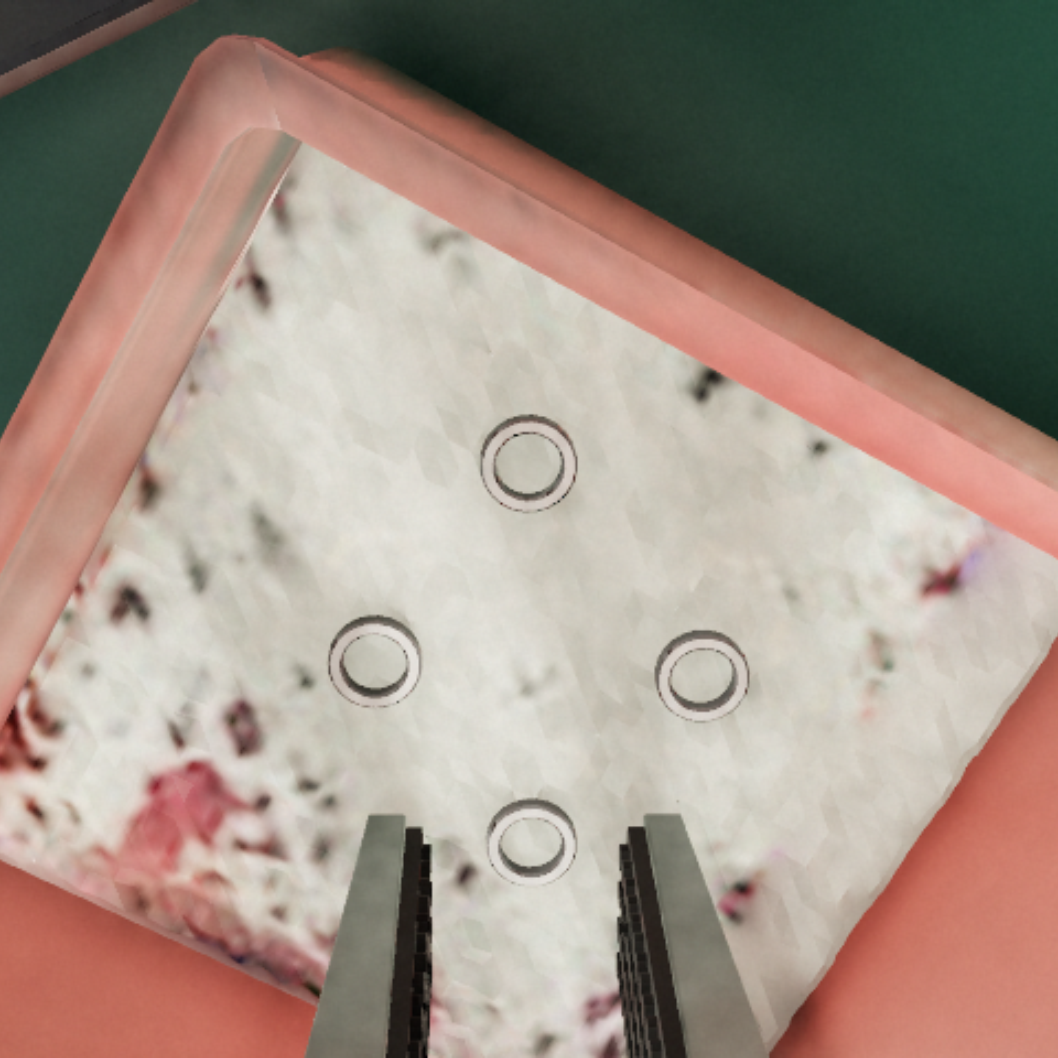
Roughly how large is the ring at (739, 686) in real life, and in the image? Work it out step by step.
Real span ≈ 1.1 cm
Edge pixels: (654, 676), (749, 676)
Span in pixels = 749 - 654 = 95 px
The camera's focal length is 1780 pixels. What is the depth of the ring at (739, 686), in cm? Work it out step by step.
Depth = focal length * real span / span in pixels = 1780 * 1.1 / 95 = 20.6 cm
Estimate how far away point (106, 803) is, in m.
0.22
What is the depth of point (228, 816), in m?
0.22
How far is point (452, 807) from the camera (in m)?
0.22
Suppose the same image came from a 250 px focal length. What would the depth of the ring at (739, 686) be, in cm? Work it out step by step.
Depth = focal length * real span / span in pixels = 250 * 1.1 / 95 = 2.9 cm
